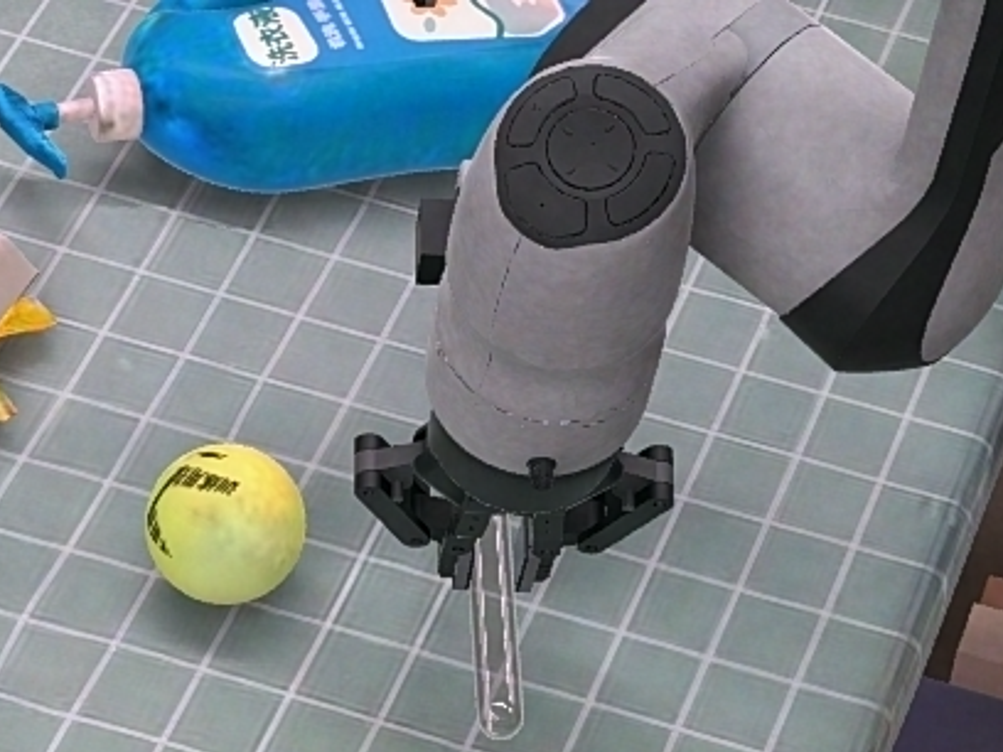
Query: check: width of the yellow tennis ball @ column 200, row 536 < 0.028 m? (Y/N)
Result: N
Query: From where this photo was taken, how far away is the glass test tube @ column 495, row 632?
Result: 2.14 m
